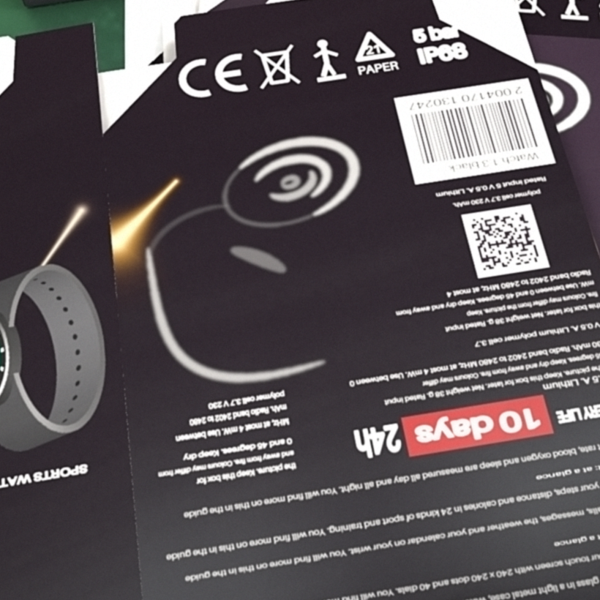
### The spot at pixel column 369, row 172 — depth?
171 mm.

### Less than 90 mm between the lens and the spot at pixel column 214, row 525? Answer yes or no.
No.

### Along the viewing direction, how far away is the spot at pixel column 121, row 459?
148 mm.

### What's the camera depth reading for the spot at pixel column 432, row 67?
181 mm.

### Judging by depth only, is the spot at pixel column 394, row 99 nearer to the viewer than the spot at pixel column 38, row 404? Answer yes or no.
No.

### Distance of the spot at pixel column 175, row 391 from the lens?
153 mm.

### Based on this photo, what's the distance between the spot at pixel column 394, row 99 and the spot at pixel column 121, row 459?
99 mm.

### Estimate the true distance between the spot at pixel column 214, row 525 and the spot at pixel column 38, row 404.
43 mm.

